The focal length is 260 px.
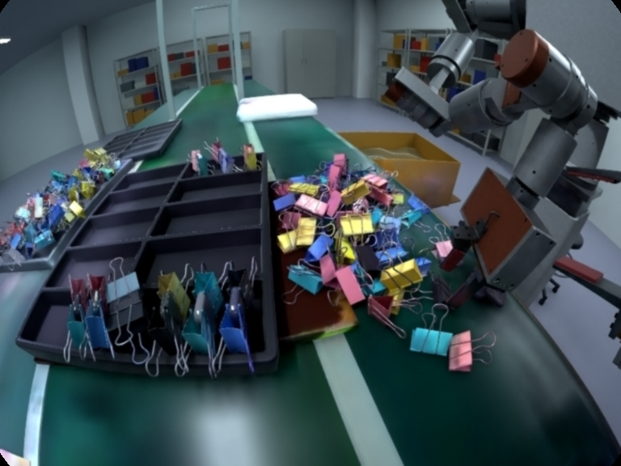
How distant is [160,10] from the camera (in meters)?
1.01

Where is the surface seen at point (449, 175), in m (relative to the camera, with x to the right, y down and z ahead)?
(0.649, -0.269, 1.083)

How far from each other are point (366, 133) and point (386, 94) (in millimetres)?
929

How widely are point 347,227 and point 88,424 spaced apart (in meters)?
0.50

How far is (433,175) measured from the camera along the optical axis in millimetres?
1084

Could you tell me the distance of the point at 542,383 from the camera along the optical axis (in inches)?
8.88

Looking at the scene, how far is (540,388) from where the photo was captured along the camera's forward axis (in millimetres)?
220

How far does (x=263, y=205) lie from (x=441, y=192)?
986 mm

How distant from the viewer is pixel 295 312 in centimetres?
34.5

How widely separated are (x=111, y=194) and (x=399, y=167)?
105.0 centimetres

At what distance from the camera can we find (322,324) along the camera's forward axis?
32.9cm

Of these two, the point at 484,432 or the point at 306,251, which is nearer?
the point at 484,432

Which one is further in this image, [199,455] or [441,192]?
[441,192]

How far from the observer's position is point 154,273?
0.38 m

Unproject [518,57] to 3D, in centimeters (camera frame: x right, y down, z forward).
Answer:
(19.7, -16.7, 15.2)

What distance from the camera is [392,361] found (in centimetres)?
29.5

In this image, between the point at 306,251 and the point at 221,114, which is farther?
the point at 221,114
